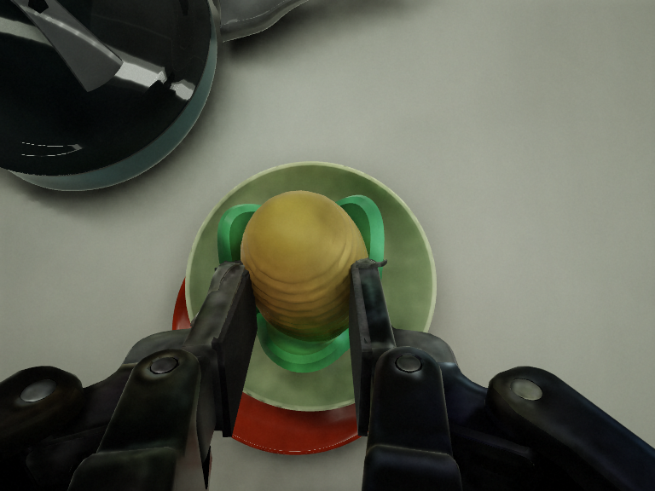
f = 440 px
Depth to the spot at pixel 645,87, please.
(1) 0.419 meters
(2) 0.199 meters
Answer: (2) 0.199 meters
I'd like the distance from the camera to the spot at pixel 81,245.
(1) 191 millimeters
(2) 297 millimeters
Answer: (1) 191 millimeters
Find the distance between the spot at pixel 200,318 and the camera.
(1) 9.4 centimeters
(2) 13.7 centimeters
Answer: (1) 9.4 centimeters
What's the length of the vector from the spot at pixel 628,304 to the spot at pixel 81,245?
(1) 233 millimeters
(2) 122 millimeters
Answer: (1) 233 millimeters
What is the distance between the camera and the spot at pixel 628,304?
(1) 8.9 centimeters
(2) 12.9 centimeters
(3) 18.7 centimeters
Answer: (3) 18.7 centimeters
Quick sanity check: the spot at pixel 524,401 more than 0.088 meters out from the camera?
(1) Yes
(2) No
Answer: (2) No
